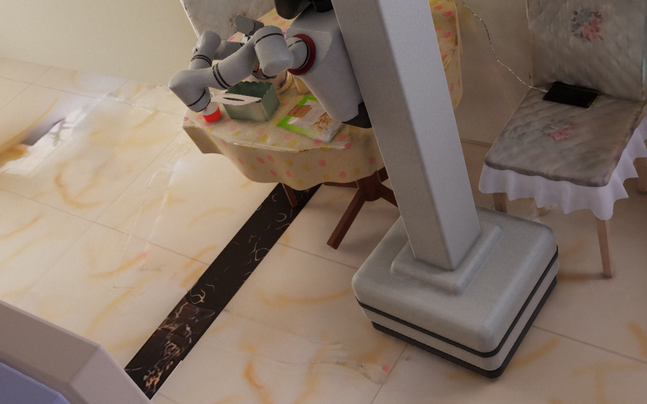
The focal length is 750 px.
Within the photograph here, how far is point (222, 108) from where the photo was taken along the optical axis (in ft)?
8.900

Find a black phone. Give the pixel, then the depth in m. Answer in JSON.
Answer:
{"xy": [569, 96], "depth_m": 2.618}

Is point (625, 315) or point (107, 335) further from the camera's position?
point (107, 335)

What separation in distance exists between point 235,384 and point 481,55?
5.202 ft

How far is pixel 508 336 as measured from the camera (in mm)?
2408

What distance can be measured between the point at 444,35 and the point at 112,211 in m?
1.983

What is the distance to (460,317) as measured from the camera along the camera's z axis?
234.8cm

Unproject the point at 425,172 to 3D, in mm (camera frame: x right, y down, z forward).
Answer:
(289, -83, 2138)

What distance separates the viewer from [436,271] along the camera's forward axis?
2451mm

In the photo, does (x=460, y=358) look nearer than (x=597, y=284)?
Yes

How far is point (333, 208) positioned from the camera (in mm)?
3313

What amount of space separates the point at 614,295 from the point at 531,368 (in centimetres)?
40.1

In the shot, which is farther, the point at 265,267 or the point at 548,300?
the point at 265,267

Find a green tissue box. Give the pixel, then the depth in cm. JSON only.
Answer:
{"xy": [254, 102], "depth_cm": 251.9}

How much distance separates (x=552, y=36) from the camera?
256.2 centimetres

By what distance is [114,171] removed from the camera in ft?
13.202

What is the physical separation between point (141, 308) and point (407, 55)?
1.848 metres

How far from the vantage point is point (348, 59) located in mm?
1988

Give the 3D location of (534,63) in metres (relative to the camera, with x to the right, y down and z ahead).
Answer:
(0.748, -0.492, 2.678)
